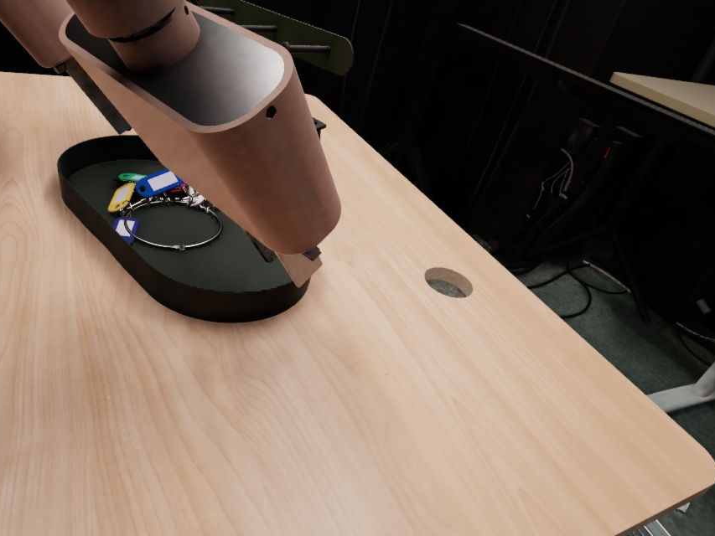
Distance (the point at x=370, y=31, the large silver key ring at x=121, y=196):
154.7 cm
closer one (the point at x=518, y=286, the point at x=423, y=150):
the point at x=518, y=286
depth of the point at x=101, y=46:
23.9 cm
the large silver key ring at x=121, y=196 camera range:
48.8 cm
